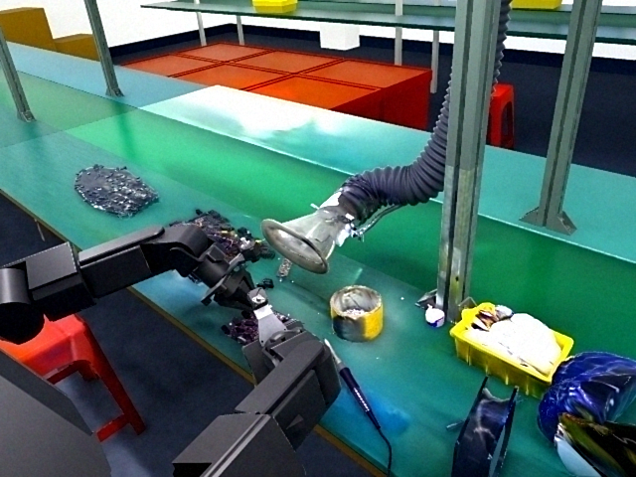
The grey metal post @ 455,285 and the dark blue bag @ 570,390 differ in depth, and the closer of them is the dark blue bag.
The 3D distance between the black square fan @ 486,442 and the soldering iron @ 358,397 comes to 23.8 cm.
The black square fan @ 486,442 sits 58.6 cm from the camera.
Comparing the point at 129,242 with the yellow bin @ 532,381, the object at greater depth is the point at 129,242.
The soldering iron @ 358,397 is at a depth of 78.6 cm.
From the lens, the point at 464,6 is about 67.5 cm away.
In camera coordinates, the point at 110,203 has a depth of 141.8 cm.
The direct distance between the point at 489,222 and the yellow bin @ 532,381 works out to 54.4 cm.
